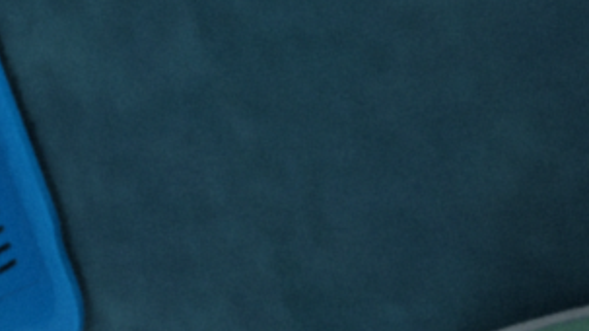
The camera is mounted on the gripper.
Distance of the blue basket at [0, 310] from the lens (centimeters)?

40.0 cm, roughly.

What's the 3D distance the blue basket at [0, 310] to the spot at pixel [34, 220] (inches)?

~1.5 in

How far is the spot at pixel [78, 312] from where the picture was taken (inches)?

Its depth is about 16.2 in.

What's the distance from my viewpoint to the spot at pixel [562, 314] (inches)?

The spot at pixel [562, 314] sits about 12.3 in away.

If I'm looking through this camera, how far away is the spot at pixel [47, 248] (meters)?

The depth is 0.410 m.

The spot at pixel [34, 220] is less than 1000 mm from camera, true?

yes

